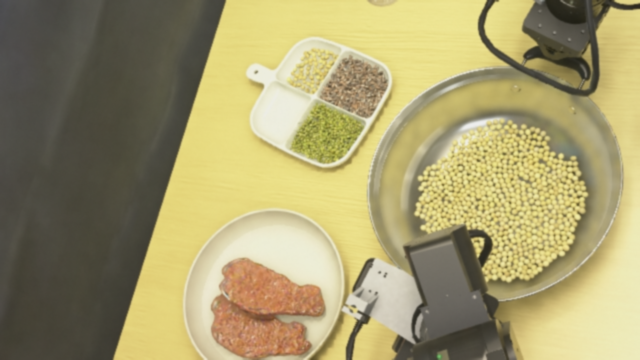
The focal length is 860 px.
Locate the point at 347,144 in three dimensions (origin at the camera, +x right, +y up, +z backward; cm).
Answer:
(3.5, 4.5, -109.5)

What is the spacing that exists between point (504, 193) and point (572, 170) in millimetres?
81

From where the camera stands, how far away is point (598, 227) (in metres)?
0.926

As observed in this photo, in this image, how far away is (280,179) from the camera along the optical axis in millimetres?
1125

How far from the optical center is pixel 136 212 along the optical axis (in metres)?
1.239

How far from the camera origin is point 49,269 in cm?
108.1

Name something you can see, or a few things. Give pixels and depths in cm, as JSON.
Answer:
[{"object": "white divided dish", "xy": [329, 110], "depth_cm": 112.1}, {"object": "steel pot", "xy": [467, 99], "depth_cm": 102.2}, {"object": "red raw meat slice", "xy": [281, 339], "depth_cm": 102.1}]

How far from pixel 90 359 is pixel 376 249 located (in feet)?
1.389

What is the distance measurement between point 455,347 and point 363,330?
1.226 ft

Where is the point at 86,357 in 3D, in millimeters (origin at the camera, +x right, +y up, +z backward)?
(-311, -236, -1148)

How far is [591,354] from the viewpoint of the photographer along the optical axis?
907 millimetres

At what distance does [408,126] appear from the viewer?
3.329 feet

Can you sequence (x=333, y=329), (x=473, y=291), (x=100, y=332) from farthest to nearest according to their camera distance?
(x=100, y=332)
(x=333, y=329)
(x=473, y=291)

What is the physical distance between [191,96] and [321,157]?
1.025ft

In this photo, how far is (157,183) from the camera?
1.274 metres

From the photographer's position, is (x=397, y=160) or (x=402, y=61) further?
(x=402, y=61)

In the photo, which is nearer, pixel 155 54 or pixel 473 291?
pixel 473 291

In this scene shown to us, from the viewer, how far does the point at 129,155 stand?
1.205 meters
